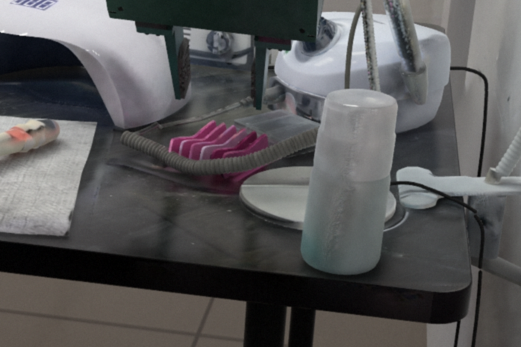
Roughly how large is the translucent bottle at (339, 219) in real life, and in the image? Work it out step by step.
Physical size ≈ 4.6 cm
Edge pixels: (304, 215), (384, 226)
Size in pixels = sqrt((384 - 304)^2 + (226 - 215)^2) = 81 px
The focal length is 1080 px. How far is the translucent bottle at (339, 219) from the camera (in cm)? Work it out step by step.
Distance from the camera = focal length * physical size / size in pixels = 1080 * 4.6 / 81 = 61.3 cm
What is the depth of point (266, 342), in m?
0.78
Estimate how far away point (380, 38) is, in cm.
84.9
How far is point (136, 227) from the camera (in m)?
0.66
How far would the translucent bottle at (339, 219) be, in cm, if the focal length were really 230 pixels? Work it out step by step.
Distance from the camera = focal length * physical size / size in pixels = 230 * 4.6 / 81 = 13.1 cm
